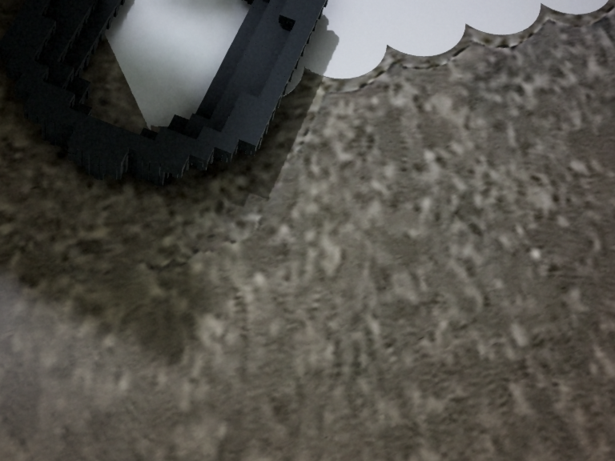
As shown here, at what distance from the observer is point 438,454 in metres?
0.443

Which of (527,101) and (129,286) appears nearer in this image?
(129,286)

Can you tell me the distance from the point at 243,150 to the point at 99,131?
0.174 ft

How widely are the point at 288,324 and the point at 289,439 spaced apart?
1.71 inches

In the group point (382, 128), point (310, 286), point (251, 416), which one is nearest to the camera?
point (251, 416)

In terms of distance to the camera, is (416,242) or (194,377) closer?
(194,377)

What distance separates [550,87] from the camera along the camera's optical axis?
533mm

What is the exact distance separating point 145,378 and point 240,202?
79mm

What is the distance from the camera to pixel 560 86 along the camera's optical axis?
1.750ft

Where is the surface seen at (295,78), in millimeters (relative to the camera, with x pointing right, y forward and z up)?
(-5, 515, 60)

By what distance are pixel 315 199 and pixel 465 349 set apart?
8.0 cm

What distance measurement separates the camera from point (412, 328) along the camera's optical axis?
1.530 feet

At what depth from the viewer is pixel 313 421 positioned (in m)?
0.443

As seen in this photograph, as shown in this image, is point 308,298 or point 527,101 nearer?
point 308,298

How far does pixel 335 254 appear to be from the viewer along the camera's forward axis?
18.79 inches

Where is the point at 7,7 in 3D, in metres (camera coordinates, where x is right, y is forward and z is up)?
(-0.119, 0.514, 0.088)

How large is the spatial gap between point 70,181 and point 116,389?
0.278 feet

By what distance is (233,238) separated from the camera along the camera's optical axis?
0.475 metres

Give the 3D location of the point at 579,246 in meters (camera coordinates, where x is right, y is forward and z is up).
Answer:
(0.104, 0.495, -0.006)

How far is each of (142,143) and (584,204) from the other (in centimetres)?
17.2

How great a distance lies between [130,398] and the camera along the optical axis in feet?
1.435

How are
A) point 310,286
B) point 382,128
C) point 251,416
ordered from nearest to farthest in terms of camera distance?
point 251,416, point 310,286, point 382,128

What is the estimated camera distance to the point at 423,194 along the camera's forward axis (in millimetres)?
497
